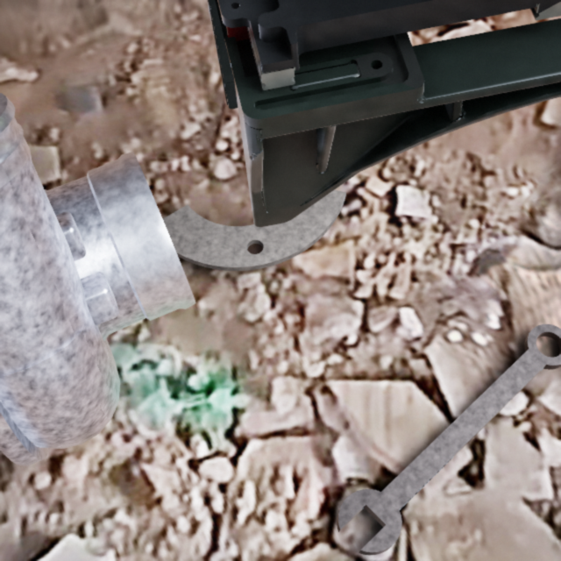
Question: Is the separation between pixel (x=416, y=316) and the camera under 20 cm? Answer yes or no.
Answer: no

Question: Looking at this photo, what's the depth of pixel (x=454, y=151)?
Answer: 49.0 cm or so.

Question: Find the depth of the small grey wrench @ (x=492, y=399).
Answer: Its depth is about 42.1 cm.

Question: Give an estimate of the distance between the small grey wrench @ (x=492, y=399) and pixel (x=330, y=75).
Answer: I get 17.0 cm.

